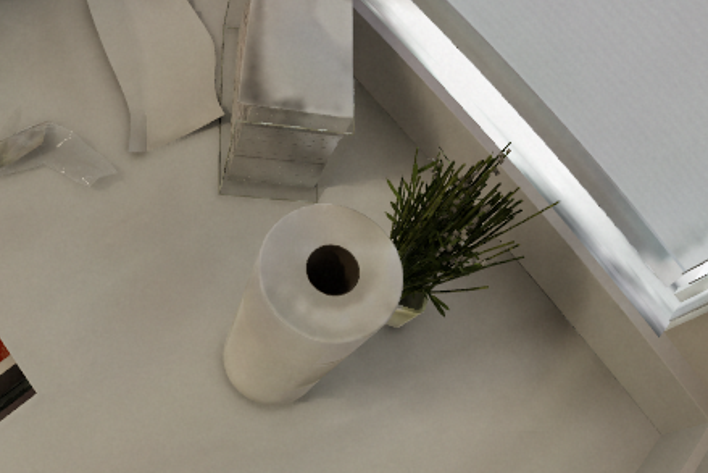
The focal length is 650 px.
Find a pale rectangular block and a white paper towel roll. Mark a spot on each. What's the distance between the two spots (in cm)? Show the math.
Pale rectangular block: pixel (299, 49), depth: about 68.5 cm
White paper towel roll: pixel (318, 265), depth: about 53.0 cm
Offset in the image plane: about 24.2 cm
Depth offset = 68.5 - 53.0 = 15.5 cm
Total distance = sqrt(offset in the image plane^2 + depth offset^2) = sqrt(24.2^2 + 15.5^2) = 28.7 cm
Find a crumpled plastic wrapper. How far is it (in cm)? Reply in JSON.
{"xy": [29, 142], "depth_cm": 69.3}
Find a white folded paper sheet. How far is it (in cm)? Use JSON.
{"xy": [147, 33], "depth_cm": 82.0}
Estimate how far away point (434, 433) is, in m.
0.762
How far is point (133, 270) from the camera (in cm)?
70.4
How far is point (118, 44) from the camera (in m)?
0.788
